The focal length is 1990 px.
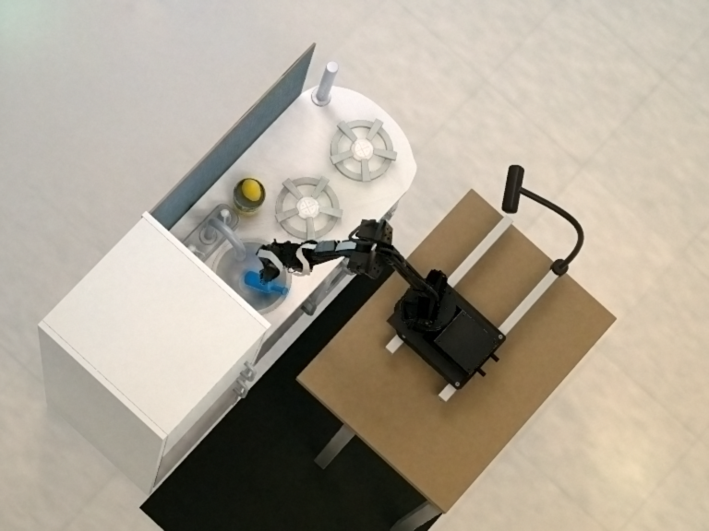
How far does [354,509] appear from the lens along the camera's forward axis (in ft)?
14.632

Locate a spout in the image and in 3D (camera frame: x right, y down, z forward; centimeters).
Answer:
(232,237), at (-23.8, -5.5, 388.4)

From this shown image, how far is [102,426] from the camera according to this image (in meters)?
4.030

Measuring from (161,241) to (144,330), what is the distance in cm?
16.8

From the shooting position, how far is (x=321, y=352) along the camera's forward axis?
3.927 m

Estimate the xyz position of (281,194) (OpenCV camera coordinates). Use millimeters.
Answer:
(-150, -146, 4078)

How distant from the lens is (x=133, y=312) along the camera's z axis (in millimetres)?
3614

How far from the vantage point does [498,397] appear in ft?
12.970

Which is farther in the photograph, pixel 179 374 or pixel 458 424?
pixel 458 424

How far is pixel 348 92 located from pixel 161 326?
795 millimetres

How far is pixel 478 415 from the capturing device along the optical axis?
394.0cm

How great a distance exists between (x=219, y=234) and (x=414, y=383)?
0.502m

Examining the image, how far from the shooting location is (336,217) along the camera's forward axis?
407.0 cm

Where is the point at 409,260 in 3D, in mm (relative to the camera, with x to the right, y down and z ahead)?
(110, -10, 3994)

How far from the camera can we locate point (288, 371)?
14.804 ft

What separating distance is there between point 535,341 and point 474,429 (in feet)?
0.720

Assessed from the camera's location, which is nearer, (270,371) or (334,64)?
(334,64)

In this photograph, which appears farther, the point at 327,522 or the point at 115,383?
the point at 327,522
